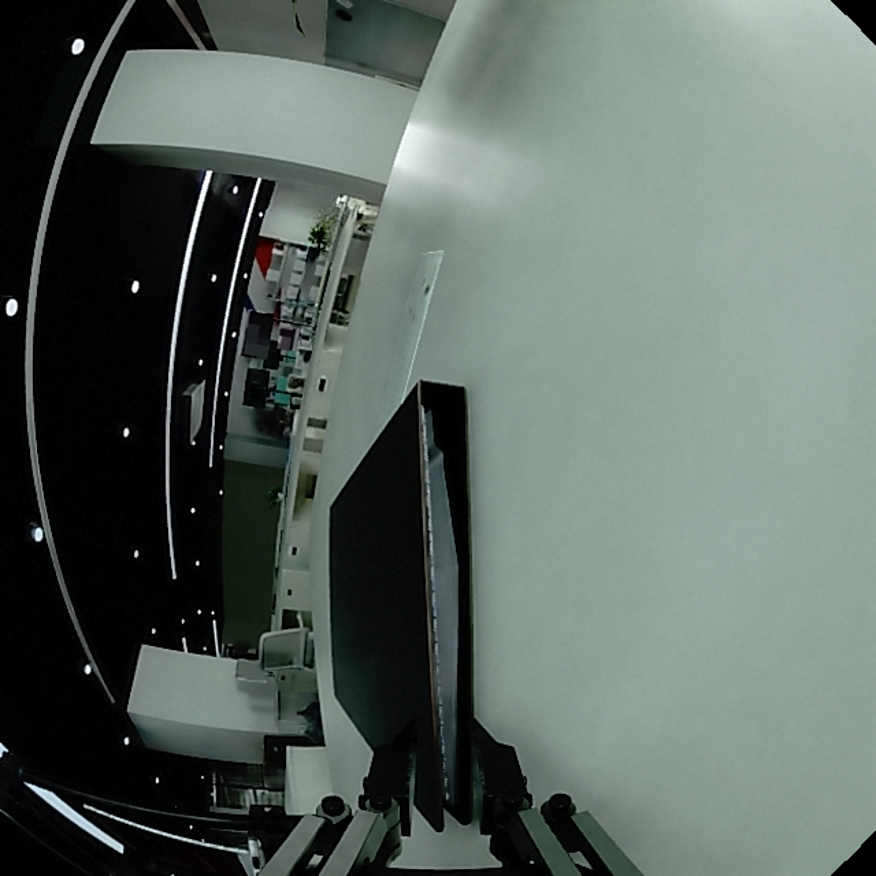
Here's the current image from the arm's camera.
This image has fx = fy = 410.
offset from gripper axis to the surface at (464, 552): right by 1.0 cm and up by 7.0 cm
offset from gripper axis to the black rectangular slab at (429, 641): left by 0.6 cm and up by 3.4 cm
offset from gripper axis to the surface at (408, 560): left by 1.7 cm and up by 6.5 cm
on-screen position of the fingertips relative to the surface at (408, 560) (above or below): below
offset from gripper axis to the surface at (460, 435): right by 1.0 cm and up by 12.9 cm
